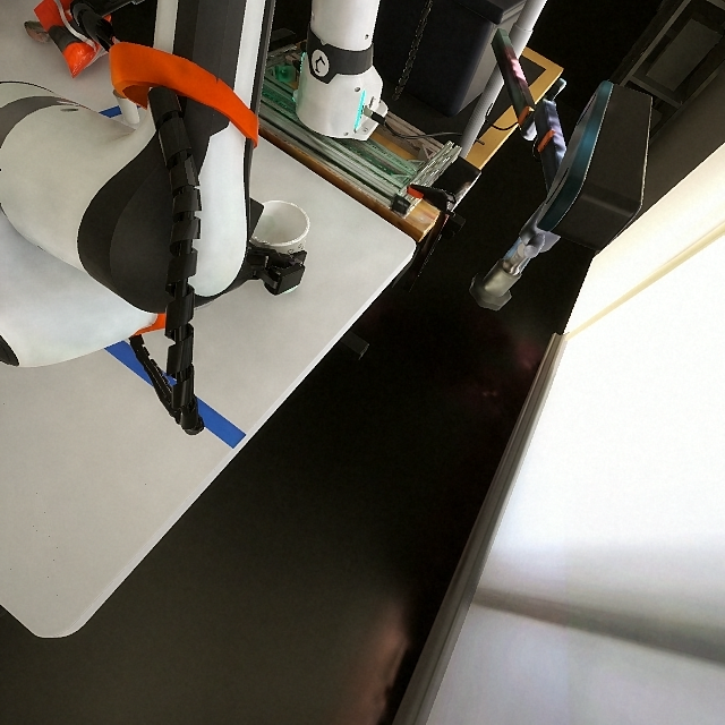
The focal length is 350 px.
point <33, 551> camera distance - 357 millimetres
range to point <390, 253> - 678 millimetres
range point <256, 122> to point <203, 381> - 351 millimetres
